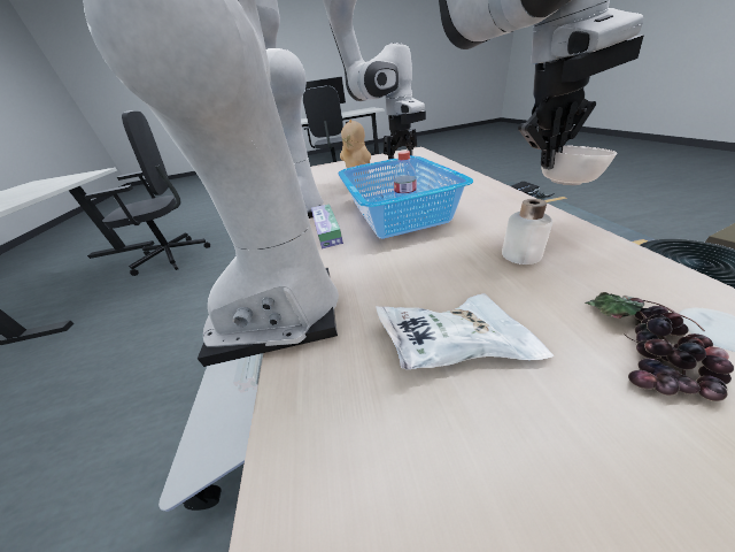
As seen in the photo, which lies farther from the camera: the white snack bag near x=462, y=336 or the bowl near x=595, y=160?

bowl

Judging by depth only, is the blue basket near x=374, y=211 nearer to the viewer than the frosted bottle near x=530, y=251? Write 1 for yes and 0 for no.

0

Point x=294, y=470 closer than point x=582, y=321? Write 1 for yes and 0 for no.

1

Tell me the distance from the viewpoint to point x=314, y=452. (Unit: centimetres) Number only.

28.0

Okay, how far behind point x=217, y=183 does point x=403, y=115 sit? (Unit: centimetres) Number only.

54.3

